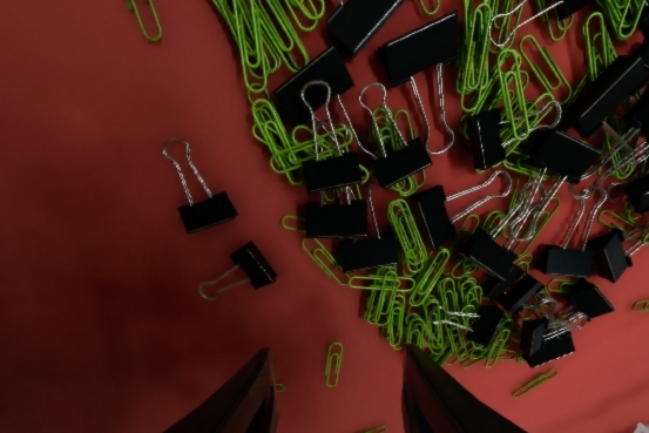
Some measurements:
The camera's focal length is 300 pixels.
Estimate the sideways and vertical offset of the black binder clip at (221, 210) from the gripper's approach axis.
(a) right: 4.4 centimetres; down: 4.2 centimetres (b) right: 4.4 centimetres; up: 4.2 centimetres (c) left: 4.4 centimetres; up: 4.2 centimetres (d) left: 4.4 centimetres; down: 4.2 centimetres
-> (c)
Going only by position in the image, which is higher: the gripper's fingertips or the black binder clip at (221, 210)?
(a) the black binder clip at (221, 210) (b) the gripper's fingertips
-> (a)
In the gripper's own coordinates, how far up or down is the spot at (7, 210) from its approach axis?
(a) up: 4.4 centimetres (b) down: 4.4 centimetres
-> (a)
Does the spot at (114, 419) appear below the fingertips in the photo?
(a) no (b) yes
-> (b)
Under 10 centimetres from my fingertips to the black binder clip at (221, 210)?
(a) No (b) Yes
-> (b)
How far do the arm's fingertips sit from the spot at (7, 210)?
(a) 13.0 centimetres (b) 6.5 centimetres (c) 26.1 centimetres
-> (a)
